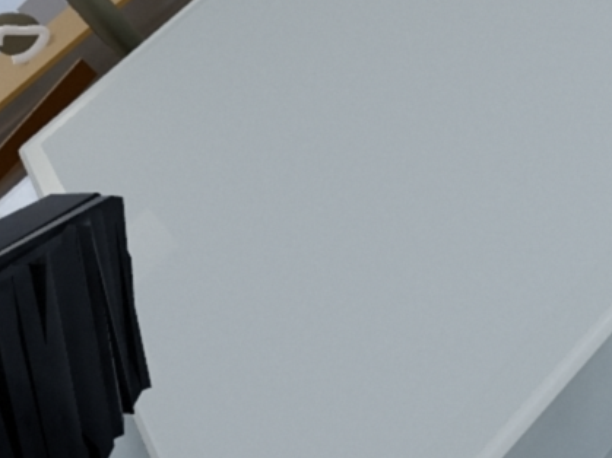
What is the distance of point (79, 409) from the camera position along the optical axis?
73 mm

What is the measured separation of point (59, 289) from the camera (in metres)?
0.069

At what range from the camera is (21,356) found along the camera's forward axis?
0.060 meters

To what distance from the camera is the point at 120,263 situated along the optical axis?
0.268ft

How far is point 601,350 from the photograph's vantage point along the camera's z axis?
0.508 ft

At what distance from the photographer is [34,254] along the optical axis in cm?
6.5
